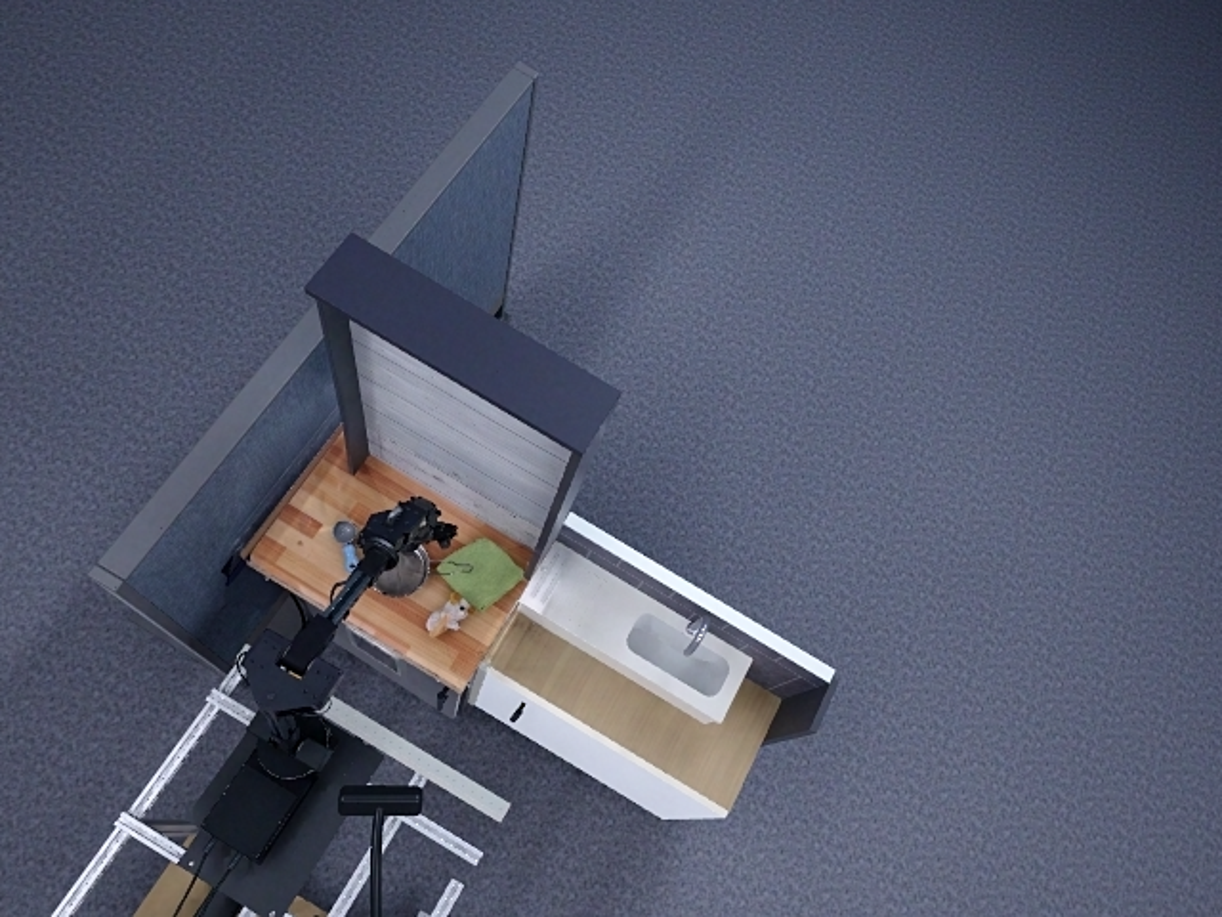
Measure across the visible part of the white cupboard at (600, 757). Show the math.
Physical size ≈ 45.7 cm
Edge pixels: (482, 685), (702, 819)
Size in the image = sqrt((702 - 482)^2 + (819 - 685)^2) = 258 px
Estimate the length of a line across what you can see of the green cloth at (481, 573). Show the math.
Physical size ≈ 10.2 cm
Edge pixels: (458, 550), (503, 595)
Size in the image = sqrt((503 - 458)^2 + (595 - 550)^2) = 64 px
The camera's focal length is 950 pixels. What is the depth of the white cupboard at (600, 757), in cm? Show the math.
Distance = focal length * physical size / size in the image = 950 * 45.7 / 258 = 168.3 cm
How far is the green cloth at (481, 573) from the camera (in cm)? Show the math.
Distance = focal length * physical size / size in the image = 950 * 10.2 / 64 = 151.4 cm
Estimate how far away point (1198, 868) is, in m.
2.17
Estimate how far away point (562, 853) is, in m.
1.94
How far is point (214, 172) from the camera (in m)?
2.36
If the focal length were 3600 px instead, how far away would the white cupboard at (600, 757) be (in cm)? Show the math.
Distance = focal length * physical size / size in the image = 3600 * 45.7 / 258 = 637.7 cm
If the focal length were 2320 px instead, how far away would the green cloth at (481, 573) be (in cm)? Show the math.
Distance = focal length * physical size / size in the image = 2320 * 10.2 / 64 = 369.8 cm
